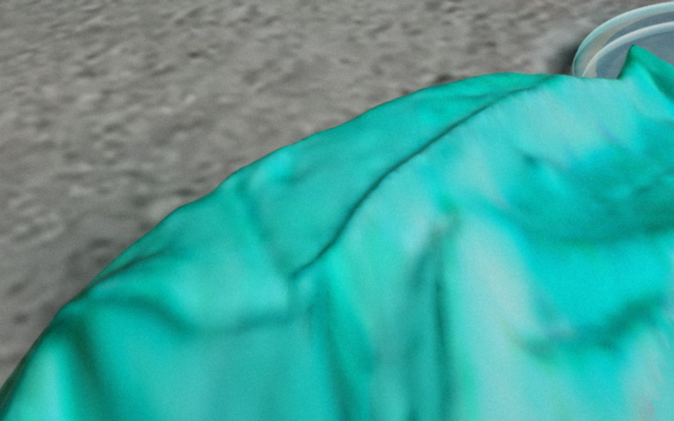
- Need depth of point (318, 194) from the camera. Answer in mm.
- Depth: 274 mm.
- Point (343, 350) vs point (622, 96), which is nearer the lens?
- Point (343, 350) is closer.
- Please tell me the depth of point (324, 217) as seen from the camera. Answer in mm.
- About 269 mm from the camera.
